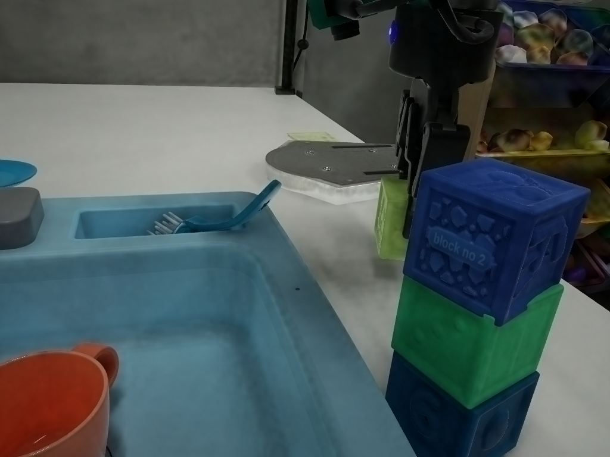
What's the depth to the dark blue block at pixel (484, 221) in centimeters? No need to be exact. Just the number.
21
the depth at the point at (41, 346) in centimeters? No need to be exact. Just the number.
27
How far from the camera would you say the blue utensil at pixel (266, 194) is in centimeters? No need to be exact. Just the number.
27
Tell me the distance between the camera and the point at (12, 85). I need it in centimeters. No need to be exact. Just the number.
103
